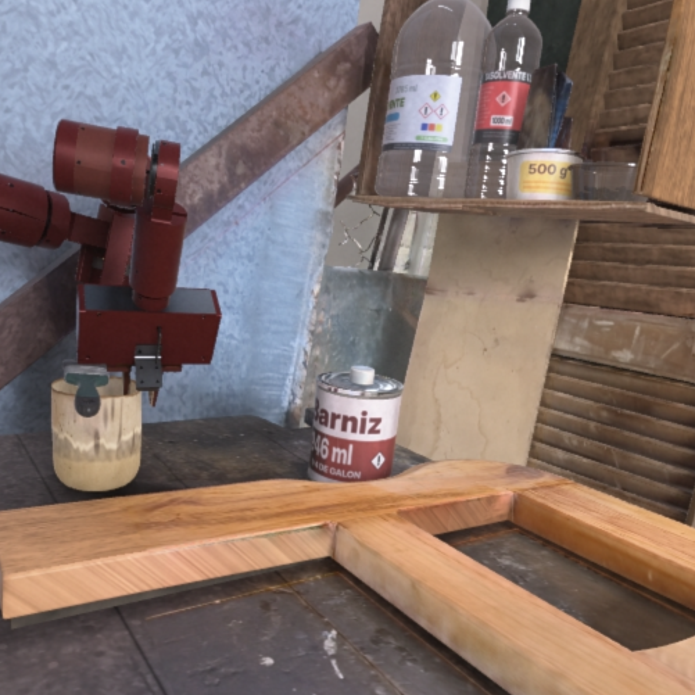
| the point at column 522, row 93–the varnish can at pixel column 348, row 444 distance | 21.7 inches |
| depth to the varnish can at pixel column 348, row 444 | 31.5 inches |
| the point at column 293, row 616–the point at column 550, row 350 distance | 28.0 inches |
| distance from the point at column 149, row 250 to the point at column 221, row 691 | 15.1 inches |
